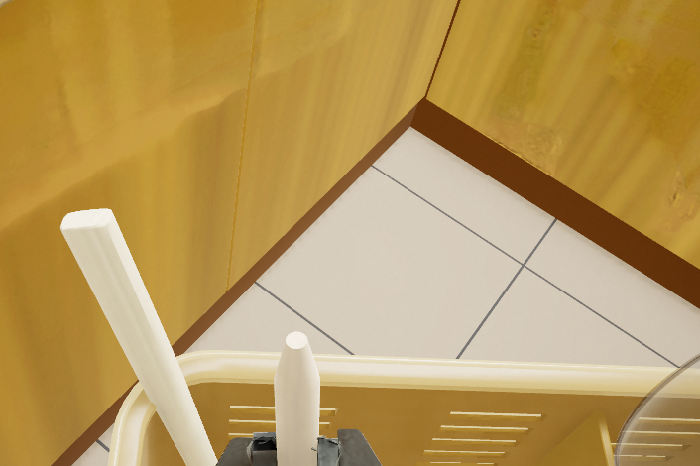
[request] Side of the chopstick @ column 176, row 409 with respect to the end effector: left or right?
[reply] Left.
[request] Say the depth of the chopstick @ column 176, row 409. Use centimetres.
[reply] 15.0 cm.
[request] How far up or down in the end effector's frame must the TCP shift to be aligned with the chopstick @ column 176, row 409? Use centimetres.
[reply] Down by 3.2 cm.
